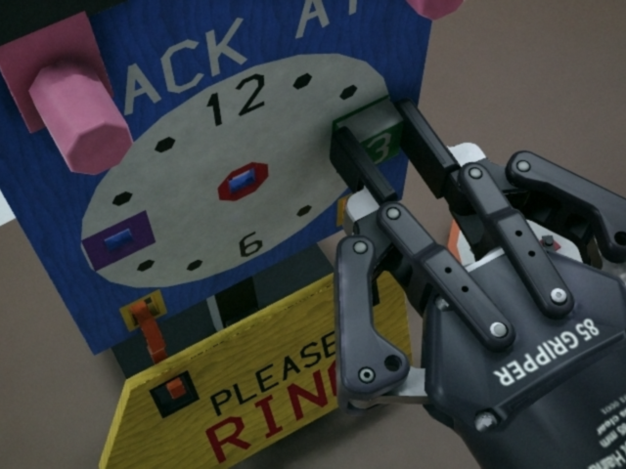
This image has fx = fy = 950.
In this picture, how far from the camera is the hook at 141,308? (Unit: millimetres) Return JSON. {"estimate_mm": 421}
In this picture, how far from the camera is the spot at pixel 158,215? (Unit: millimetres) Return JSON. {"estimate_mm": 359}
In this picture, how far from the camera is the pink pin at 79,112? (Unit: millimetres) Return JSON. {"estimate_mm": 241}
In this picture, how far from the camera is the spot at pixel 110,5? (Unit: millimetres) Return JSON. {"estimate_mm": 248}
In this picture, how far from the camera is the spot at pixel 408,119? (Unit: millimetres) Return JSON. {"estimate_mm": 367}
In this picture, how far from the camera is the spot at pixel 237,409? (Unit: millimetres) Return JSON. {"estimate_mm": 506}
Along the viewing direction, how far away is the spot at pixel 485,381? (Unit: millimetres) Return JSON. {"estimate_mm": 316}
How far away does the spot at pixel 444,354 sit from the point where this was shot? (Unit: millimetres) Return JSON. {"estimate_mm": 320}
